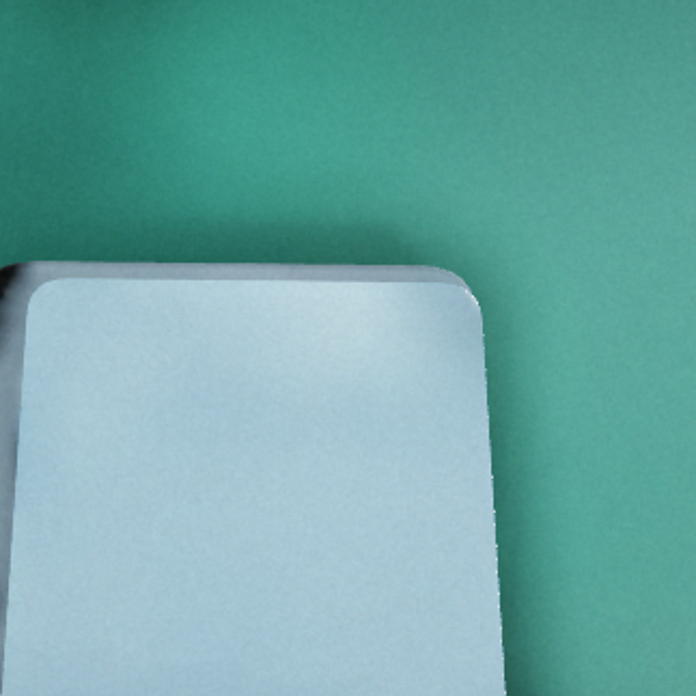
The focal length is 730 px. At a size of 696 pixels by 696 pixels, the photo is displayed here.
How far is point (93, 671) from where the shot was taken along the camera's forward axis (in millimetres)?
88

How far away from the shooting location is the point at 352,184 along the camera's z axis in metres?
0.147

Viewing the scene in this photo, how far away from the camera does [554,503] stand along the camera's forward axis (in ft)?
0.430

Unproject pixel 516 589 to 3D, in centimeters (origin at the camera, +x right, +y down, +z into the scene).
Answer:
(2.8, 4.2, 12.4)

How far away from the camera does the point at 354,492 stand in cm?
10.3

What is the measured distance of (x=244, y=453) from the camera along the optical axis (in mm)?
102

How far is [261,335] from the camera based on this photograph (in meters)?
0.109

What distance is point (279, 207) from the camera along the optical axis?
0.143 metres

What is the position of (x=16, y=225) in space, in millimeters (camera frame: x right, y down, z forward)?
(-62, -22, 133)

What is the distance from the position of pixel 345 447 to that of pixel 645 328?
0.226 ft

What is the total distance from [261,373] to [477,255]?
0.184 ft

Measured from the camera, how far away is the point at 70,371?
10.2 cm

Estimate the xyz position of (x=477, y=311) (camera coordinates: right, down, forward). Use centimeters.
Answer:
(1.8, -0.4, 11.7)

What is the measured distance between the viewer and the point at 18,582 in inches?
3.54
